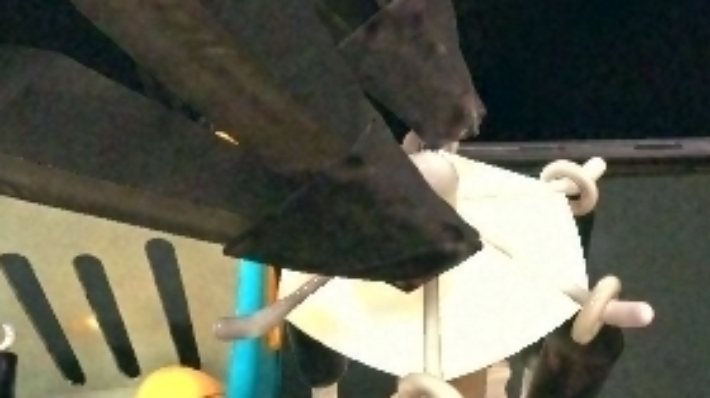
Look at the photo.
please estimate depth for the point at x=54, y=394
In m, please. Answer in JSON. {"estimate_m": 0.335}
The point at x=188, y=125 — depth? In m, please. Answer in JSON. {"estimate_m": 0.088}
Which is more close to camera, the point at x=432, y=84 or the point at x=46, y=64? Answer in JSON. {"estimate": "point at x=46, y=64"}
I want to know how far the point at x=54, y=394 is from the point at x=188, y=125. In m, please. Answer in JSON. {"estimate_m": 0.296}
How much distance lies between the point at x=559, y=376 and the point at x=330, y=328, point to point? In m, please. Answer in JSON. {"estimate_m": 0.043}
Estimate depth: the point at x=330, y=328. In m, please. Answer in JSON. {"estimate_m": 0.111}
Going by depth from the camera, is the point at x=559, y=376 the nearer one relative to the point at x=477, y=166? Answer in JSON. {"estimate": true}
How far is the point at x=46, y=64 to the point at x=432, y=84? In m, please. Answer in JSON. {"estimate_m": 0.066}
